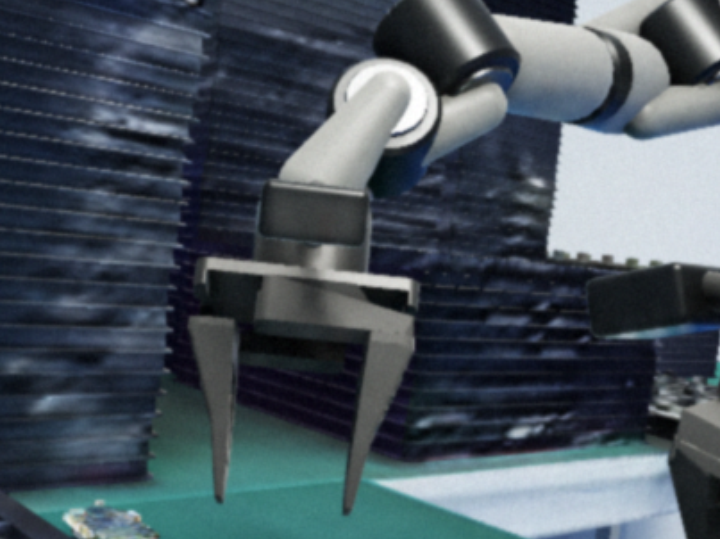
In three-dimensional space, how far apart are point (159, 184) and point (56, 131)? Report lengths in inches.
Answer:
approximately 3.3 in
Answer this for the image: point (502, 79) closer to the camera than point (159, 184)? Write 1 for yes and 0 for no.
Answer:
1
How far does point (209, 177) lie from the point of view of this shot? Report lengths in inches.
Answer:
approximately 47.4 in
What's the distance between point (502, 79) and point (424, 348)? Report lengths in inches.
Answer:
approximately 14.6 in
